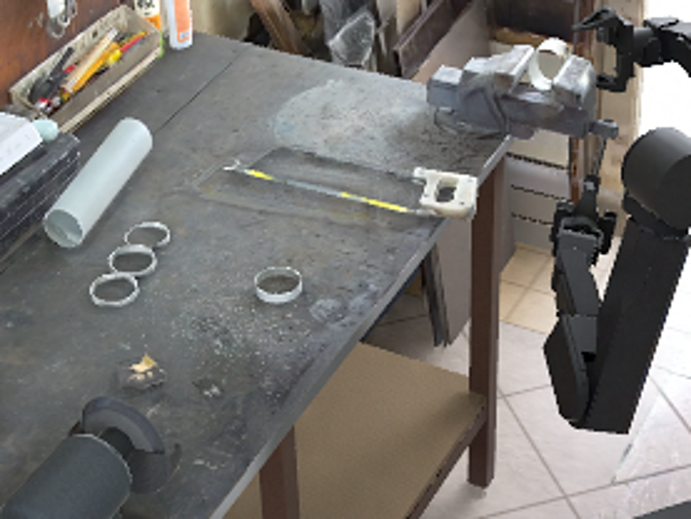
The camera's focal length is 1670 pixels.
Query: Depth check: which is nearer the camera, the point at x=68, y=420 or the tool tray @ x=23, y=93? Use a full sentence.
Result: Comparing the point at x=68, y=420 with the tool tray @ x=23, y=93, the nearer to the camera is the point at x=68, y=420.
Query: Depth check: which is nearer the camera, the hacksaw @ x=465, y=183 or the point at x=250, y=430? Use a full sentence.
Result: Comparing the hacksaw @ x=465, y=183 with the point at x=250, y=430, the nearer to the camera is the point at x=250, y=430.
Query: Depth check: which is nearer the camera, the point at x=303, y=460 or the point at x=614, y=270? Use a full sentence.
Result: Comparing the point at x=303, y=460 with the point at x=614, y=270, the nearer to the camera is the point at x=614, y=270.
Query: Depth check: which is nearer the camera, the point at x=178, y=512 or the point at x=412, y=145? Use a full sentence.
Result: Comparing the point at x=178, y=512 with the point at x=412, y=145, the nearer to the camera is the point at x=178, y=512.
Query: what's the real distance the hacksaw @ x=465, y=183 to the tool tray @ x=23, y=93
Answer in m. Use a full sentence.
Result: A string stretched from the hacksaw @ x=465, y=183 to the tool tray @ x=23, y=93 would measure 0.80 m.
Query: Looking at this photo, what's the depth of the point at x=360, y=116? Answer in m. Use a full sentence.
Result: Looking through the camera, the point at x=360, y=116 is about 3.07 m away.
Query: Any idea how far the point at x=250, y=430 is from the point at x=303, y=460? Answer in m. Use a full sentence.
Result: The direct distance between the point at x=250, y=430 and the point at x=303, y=460 works out to 0.90 m.
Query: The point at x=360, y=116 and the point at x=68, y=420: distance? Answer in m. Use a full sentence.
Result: The actual distance between the point at x=360, y=116 and the point at x=68, y=420 is close to 0.93 m.
